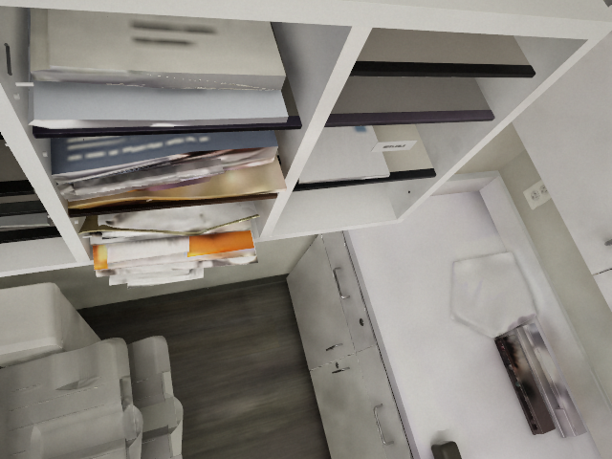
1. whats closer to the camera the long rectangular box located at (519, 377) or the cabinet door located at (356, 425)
the long rectangular box
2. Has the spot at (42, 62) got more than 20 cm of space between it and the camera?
yep
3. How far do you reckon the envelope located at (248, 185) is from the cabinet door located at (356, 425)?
126 cm
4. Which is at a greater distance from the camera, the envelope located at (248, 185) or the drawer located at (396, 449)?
the drawer
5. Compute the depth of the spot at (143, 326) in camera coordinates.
183 cm
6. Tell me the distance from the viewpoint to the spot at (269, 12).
27 cm
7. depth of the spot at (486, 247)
145 cm
